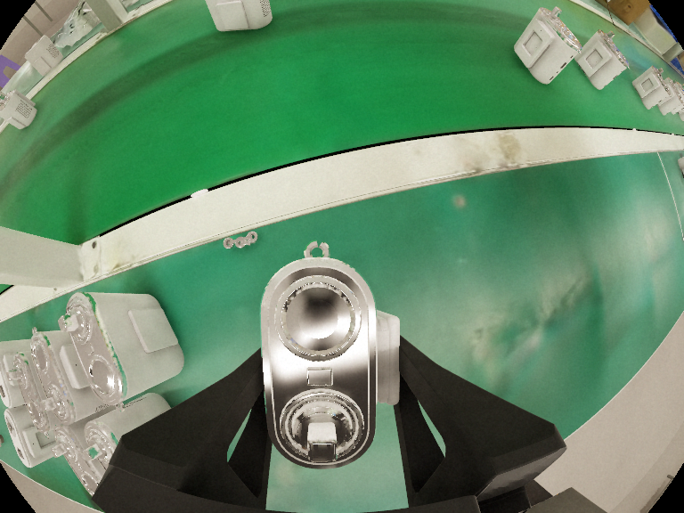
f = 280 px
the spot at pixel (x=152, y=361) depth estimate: 14.5 centimetres.
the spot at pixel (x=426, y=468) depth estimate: 7.1 centimetres.
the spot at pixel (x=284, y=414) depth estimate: 7.5 centimetres.
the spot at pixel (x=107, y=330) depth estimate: 11.7 centimetres.
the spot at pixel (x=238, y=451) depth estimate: 7.6 centimetres.
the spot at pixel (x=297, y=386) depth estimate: 7.8 centimetres.
